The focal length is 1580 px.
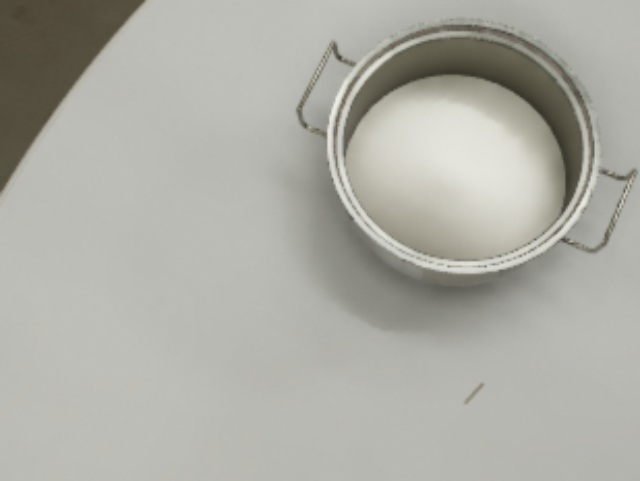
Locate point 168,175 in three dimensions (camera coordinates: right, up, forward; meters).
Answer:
(-0.059, 0.026, 0.619)

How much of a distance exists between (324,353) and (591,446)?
0.339 ft

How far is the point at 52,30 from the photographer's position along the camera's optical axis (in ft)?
4.700

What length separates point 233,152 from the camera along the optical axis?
24.48 inches

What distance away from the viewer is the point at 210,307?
0.602m

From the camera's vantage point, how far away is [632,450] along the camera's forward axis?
587 millimetres

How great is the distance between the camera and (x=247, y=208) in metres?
0.615

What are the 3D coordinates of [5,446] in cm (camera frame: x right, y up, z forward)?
(-11.8, -7.7, 58.5)

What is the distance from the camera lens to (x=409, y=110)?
2.055ft

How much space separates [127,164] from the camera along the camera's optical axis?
62.0 centimetres

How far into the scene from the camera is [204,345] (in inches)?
23.52
